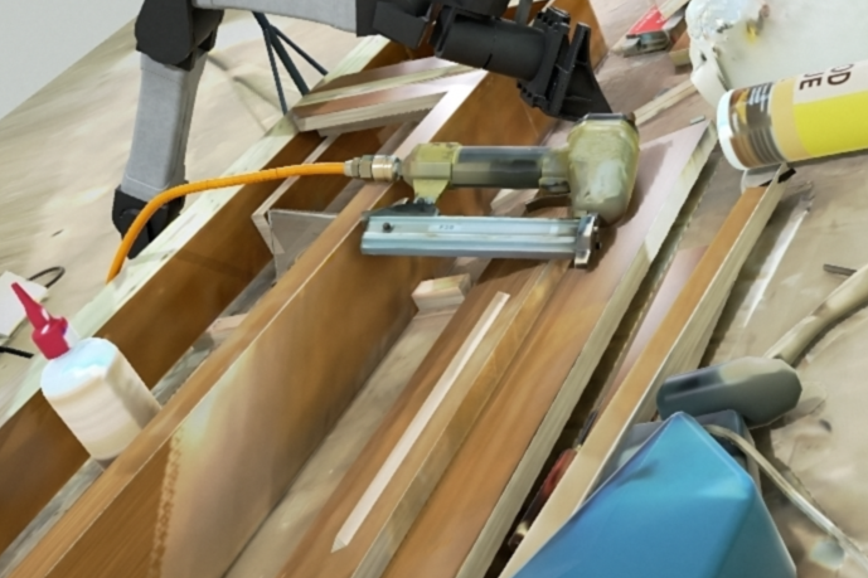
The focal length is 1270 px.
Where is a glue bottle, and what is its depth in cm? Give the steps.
Pixel: (837, 106)
Endpoints: (813, 71), (828, 154)
Span in the image = sqrt((828 - 813)^2 + (154 - 71)^2) = 84 px
Actual span: about 7.5 cm
Distance = focal length * actual span / span in the image = 1270 * 7.5 / 84 = 113.4 cm
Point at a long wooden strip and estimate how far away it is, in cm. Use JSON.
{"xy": [628, 412], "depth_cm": 90.8}
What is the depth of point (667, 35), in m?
1.563
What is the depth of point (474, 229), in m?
1.154
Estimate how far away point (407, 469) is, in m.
0.959
